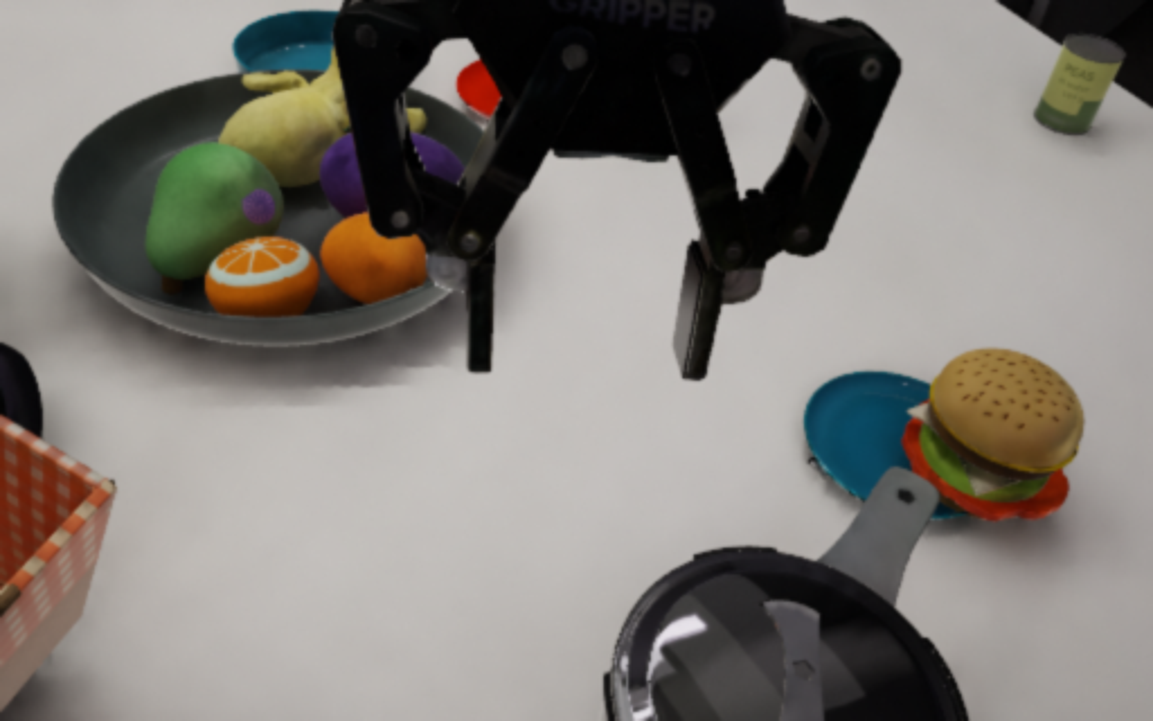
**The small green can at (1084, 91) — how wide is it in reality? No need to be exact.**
4 cm

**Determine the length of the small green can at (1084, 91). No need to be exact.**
8 cm

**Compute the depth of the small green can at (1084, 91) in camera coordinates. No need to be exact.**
77 cm

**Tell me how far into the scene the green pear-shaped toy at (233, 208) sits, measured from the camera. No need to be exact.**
55 cm

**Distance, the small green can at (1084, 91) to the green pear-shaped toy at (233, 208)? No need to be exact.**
61 cm

